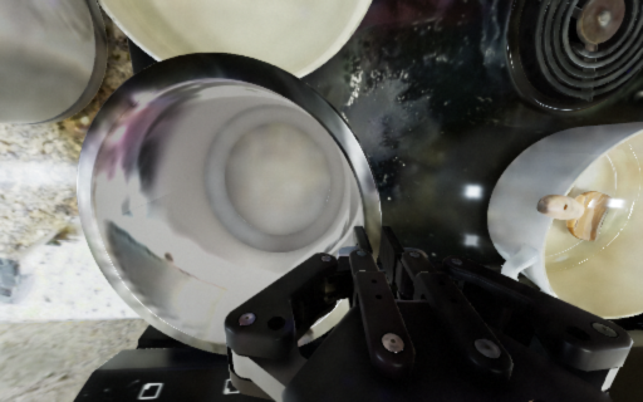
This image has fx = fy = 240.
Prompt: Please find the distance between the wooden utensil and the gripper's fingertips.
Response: 8.3in.

